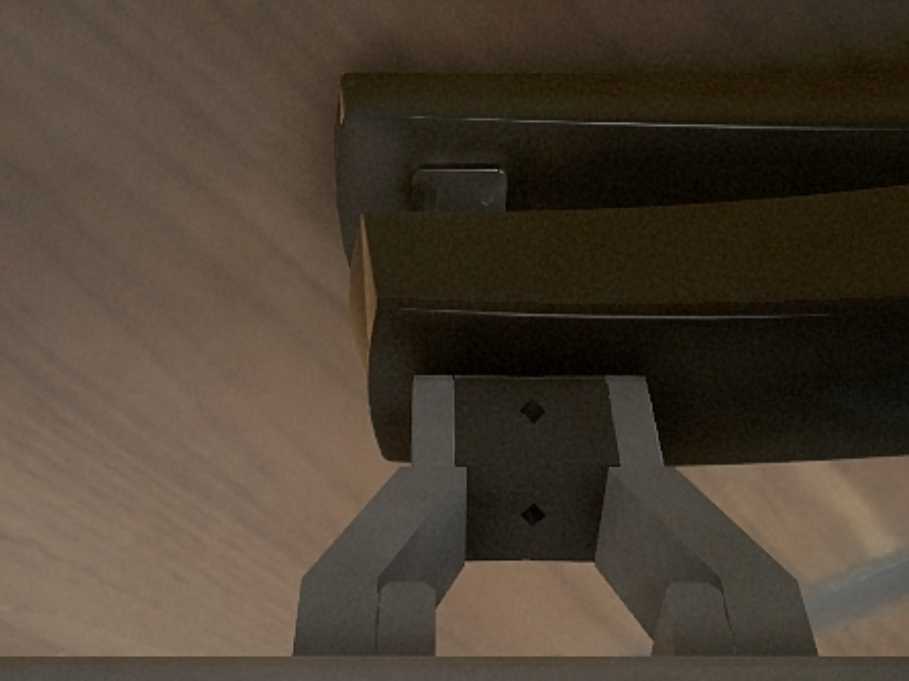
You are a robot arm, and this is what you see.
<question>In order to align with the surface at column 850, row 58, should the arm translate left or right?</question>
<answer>right</answer>
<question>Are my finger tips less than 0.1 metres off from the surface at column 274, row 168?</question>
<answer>yes</answer>
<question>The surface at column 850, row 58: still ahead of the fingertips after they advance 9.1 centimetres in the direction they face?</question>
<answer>no</answer>
